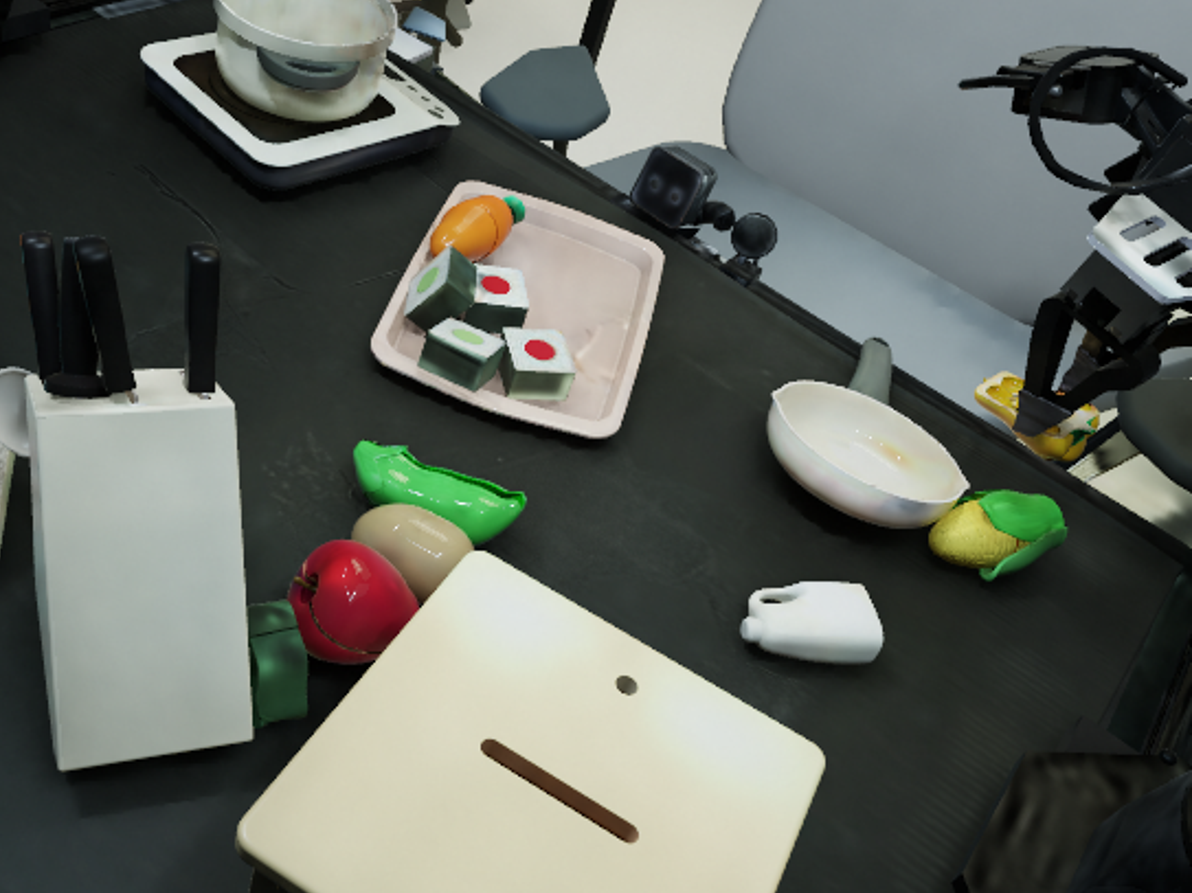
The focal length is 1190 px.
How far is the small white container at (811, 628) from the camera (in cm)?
59.9
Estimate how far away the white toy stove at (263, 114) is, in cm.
79.1
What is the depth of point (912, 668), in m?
0.613
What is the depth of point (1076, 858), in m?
0.513
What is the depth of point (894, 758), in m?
0.570
